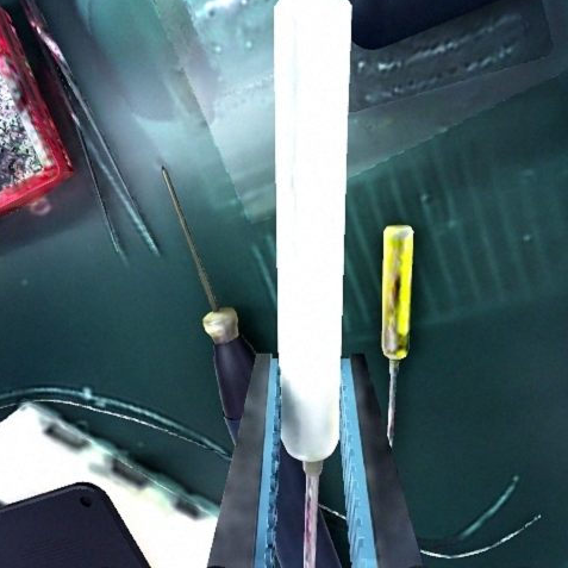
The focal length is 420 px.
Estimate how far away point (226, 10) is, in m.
0.210
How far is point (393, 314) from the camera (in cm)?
22.6
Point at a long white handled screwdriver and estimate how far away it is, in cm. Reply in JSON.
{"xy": [316, 431], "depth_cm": 13.2}
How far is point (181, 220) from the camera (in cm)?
22.1
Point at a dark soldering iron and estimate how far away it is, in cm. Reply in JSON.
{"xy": [231, 351], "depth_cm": 22.9}
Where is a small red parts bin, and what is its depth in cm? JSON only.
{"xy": [4, 31], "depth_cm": 20.8}
